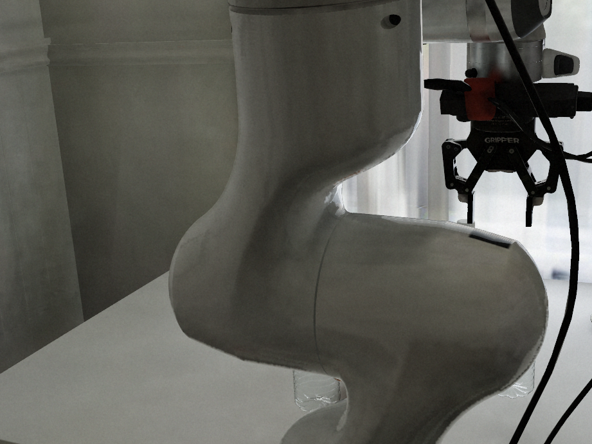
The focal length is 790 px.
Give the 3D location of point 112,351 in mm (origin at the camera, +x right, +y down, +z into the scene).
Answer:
(-297, 211, 1279)

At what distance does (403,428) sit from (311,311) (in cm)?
9.2

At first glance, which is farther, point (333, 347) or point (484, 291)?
point (333, 347)

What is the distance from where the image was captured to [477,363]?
451mm

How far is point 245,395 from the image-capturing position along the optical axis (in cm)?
111.8

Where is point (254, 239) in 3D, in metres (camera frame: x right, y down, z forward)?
(-0.025, 0.011, 0.472)

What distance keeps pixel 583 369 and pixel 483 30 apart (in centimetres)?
57.4

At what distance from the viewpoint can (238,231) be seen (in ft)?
1.571

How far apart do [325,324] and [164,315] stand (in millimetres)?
979

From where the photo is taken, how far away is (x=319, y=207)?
0.493m

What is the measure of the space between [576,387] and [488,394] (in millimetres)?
691

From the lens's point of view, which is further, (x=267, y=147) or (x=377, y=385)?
(x=377, y=385)

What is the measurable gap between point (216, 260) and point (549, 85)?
0.502m

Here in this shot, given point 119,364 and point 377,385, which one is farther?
point 119,364

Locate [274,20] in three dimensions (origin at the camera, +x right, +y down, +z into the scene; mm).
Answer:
(-11, -104, 411)

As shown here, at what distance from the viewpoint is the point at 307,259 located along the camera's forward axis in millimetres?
484

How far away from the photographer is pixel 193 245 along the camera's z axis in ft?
1.711

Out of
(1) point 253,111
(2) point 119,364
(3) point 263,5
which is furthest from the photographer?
(2) point 119,364

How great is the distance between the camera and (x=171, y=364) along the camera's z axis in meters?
1.223

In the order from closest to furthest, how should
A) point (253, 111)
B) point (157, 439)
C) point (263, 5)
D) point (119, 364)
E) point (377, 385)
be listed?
point (263, 5)
point (253, 111)
point (377, 385)
point (157, 439)
point (119, 364)

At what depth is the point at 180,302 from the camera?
0.527m

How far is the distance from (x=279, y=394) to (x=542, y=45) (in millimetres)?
580

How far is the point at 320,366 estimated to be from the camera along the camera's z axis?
0.499 metres
